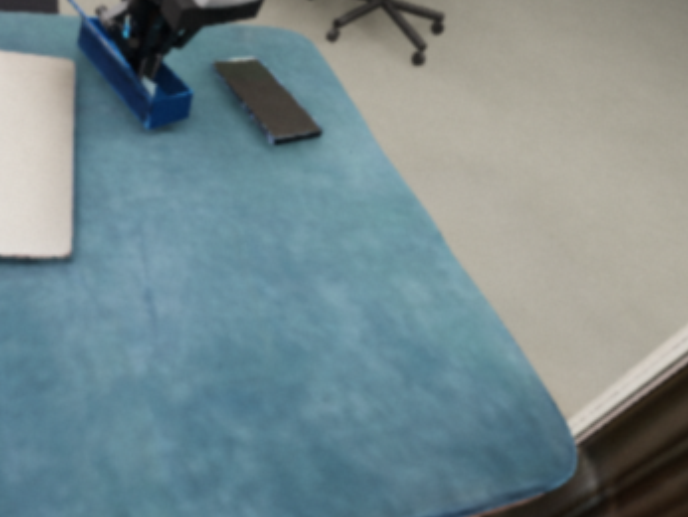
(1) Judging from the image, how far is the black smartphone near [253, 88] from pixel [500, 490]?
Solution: About 520mm apart.
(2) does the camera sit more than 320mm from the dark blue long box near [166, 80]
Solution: yes
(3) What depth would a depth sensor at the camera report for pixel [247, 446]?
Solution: Depth: 436mm.
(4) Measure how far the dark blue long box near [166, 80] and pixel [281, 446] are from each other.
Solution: They're about 439mm apart.
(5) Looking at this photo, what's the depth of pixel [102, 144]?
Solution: That's 608mm.
